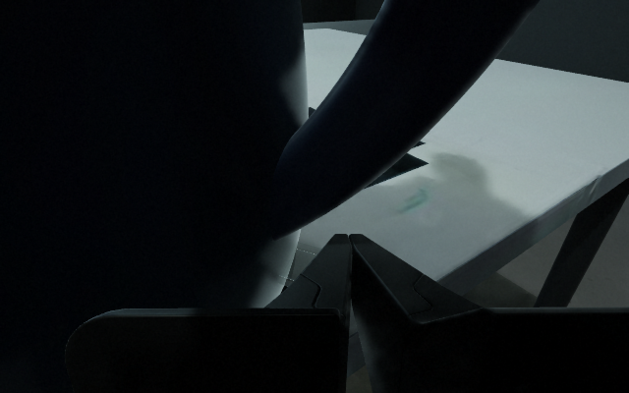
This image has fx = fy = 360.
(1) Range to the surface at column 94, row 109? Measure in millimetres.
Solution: 52 millimeters
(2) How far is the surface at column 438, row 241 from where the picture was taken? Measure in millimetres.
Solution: 183 millimeters
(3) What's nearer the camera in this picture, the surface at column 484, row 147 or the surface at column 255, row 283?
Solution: The surface at column 255, row 283
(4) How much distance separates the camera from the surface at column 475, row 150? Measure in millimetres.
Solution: 282 millimeters
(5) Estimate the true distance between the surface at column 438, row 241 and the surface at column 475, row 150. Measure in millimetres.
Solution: 131 millimeters
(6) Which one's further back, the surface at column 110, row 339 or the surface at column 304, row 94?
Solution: The surface at column 304, row 94
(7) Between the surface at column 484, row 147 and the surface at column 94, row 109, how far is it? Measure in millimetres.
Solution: 290 millimeters
